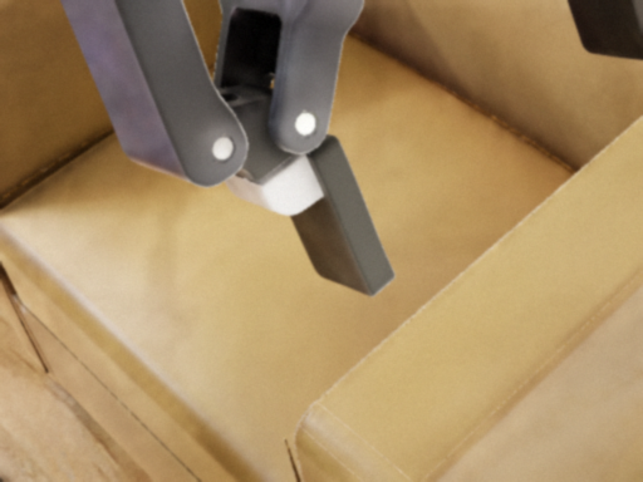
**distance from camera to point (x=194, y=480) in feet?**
4

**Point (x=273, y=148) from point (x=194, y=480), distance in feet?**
4

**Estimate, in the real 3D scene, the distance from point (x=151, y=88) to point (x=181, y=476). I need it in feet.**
4

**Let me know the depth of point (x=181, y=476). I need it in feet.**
4

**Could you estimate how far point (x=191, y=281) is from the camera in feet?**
4

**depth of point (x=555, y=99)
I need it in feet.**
4

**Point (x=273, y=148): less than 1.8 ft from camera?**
yes

